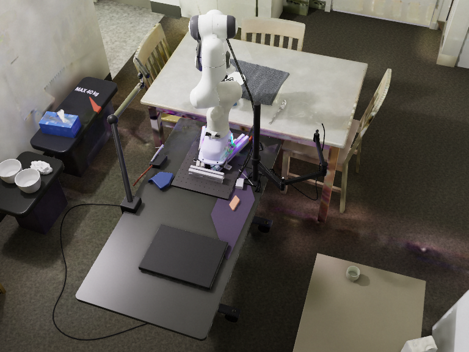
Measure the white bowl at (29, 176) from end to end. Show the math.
True span: about 14.8 cm
Endpoints: (14, 180), (40, 180)
Span in pixels = 40 - 14 = 26 px
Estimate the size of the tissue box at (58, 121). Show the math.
True span: about 24.9 cm
Endpoints: (41, 119), (81, 125)
Span in pixels = sqrt((81 - 41)^2 + (125 - 119)^2) = 40 px
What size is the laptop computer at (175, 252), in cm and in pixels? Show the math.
True span: about 34.2 cm
Endpoints: (149, 245), (219, 266)
Span in pixels = sqrt((219 - 149)^2 + (266 - 245)^2) = 73 px
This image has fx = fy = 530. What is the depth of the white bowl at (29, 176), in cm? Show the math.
Depth = focal length * true span / span in pixels = 530 * 14.8 / 26 = 301.7 cm
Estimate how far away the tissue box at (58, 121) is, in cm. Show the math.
Depth = focal length * true span / span in pixels = 530 * 24.9 / 40 = 329.9 cm
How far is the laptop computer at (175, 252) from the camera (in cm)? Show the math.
Depth = focal length * true span / span in pixels = 530 * 34.2 / 73 = 248.3 cm
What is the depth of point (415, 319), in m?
2.493
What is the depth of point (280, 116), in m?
2.991
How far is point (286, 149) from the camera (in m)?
3.252
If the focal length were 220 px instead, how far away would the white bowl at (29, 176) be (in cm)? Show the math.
Depth = focal length * true span / span in pixels = 220 * 14.8 / 26 = 125.2 cm
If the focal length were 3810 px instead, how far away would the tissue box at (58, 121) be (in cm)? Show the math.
Depth = focal length * true span / span in pixels = 3810 * 24.9 / 40 = 2371.7 cm
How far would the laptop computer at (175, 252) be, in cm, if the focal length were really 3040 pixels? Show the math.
Depth = focal length * true span / span in pixels = 3040 * 34.2 / 73 = 1424.2 cm
